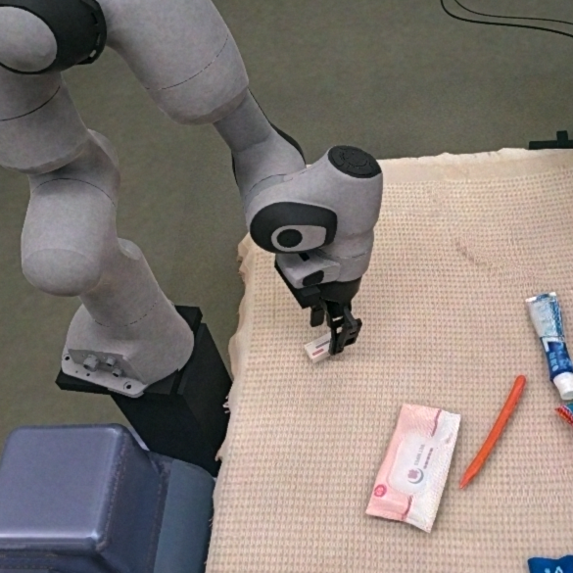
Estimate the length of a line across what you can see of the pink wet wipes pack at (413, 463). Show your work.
Real size ~ 9.0 cm
Edges: (384, 455), (447, 474)
Size in pixels = sqrt((447 - 384)**2 + (474 - 455)**2) = 66 px
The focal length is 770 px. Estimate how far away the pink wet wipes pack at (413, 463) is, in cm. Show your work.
Depth = focal length * real size / size in pixels = 770 * 9.0 / 66 = 105.0 cm
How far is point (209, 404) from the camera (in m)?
1.35
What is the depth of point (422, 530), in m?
1.04
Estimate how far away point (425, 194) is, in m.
1.40
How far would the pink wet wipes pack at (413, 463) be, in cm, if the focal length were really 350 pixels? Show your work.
Depth = focal length * real size / size in pixels = 350 * 9.0 / 66 = 47.7 cm
